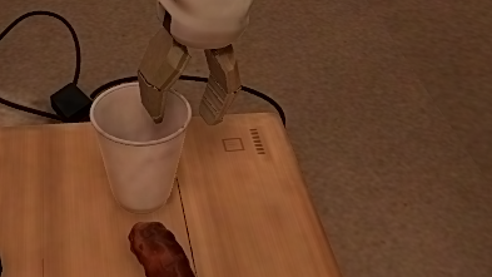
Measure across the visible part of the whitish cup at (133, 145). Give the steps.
Physical span ≈ 9.0 cm
Opposite edges: (96, 135), (178, 158)
Span in the image = √((178 − 96)² + (158 − 135)²) = 85 px
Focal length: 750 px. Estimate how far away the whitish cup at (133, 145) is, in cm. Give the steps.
Depth = focal length × physical span ÷ span in the image = 750 × 9.0 ÷ 85 = 79.4 cm
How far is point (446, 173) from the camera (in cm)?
159.1
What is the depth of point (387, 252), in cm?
140.9
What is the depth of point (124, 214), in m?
0.832
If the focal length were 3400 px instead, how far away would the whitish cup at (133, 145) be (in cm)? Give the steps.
Depth = focal length × physical span ÷ span in the image = 3400 × 9.0 ÷ 85 = 360.0 cm
